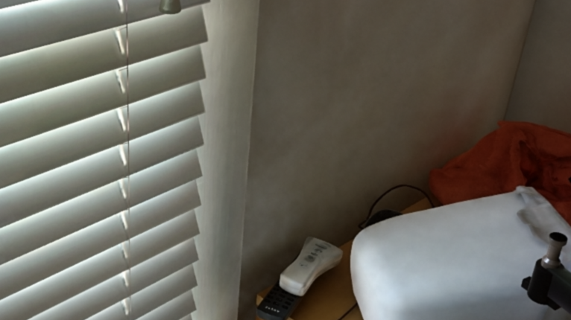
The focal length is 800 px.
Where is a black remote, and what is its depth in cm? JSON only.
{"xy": [282, 303], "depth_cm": 124.2}
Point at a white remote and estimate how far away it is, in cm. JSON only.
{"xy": [305, 268], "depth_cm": 127.6}
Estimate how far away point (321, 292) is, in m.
1.309
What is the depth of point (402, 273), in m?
1.115
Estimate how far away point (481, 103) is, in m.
1.731
